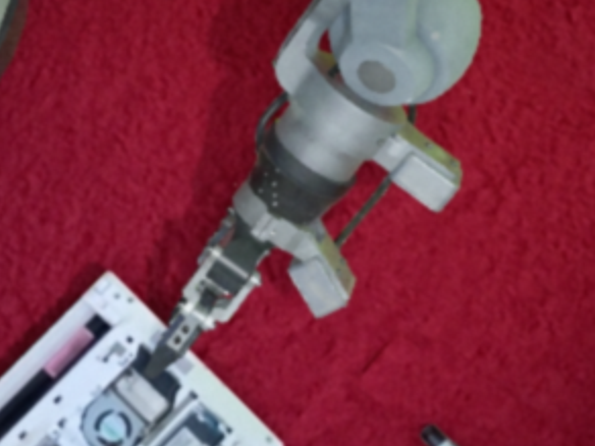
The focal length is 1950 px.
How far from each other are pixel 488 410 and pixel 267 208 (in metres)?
0.242

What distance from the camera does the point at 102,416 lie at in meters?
1.366

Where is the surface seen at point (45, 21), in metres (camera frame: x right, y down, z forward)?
(-0.194, -0.155, 1.497)

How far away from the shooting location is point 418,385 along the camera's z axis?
141.9 centimetres

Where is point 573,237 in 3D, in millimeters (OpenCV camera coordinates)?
(202, 11, 1453)

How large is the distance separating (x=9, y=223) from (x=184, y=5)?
217 millimetres

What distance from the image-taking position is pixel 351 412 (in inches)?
55.64

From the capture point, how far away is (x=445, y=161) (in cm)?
129.6

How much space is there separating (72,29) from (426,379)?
1.251ft

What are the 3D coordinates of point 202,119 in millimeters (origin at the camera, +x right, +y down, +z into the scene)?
(-72, -79, 1476)

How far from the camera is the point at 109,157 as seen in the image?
1.466m

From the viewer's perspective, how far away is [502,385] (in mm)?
1420

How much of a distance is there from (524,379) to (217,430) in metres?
0.227

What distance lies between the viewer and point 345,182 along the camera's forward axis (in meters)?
1.302

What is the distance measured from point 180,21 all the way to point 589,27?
1.019 feet

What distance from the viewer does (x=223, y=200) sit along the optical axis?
1458 mm

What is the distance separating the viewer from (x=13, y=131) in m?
1.471

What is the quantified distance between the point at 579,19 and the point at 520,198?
151 mm
